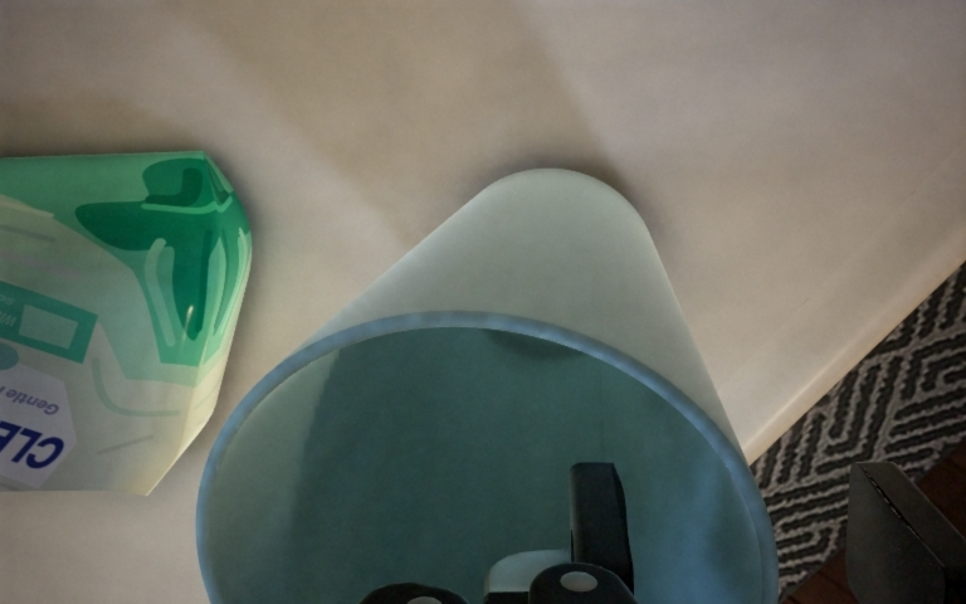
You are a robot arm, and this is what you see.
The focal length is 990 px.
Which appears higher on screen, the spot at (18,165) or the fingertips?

The spot at (18,165).

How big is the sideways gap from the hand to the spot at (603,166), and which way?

1.5 cm to the left.

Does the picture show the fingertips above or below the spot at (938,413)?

Below.

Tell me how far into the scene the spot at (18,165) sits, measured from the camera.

27.3 cm.

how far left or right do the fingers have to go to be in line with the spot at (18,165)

17.4 cm to the left.

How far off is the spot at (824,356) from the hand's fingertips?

11.2 cm.

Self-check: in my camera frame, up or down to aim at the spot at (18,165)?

Up.

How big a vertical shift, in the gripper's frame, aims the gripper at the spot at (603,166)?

4.9 cm up.

